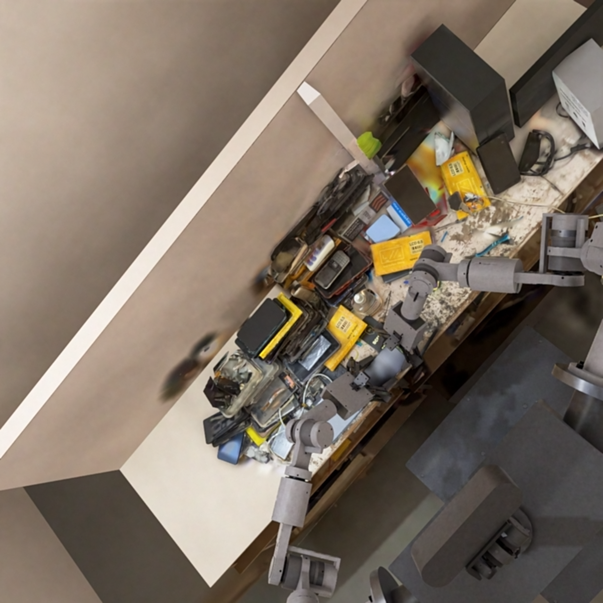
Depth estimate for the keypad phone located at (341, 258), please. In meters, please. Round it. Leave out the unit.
1.8
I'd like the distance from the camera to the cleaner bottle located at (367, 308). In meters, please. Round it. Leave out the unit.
1.7
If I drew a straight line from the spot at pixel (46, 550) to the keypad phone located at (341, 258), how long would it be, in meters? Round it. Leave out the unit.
2.0
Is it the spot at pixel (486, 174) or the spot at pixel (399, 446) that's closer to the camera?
spot at pixel (486, 174)
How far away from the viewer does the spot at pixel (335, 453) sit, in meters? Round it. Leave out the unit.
1.9
